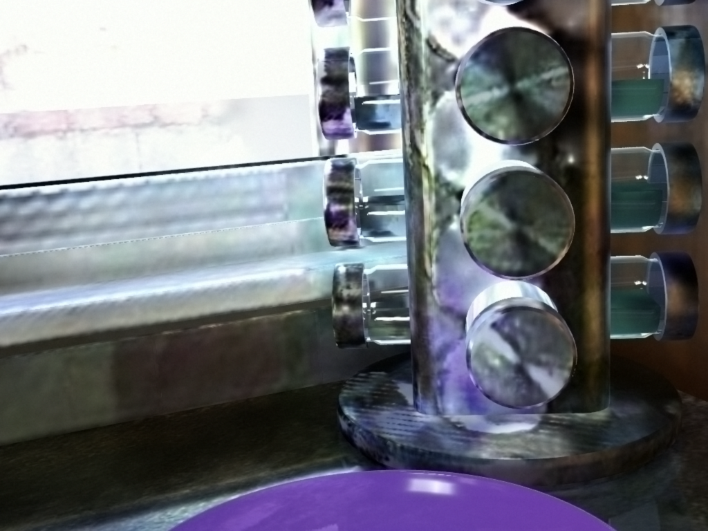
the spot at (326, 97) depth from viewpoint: 17 inches
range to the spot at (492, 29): 15 inches
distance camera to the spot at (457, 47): 15 inches
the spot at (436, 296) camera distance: 16 inches
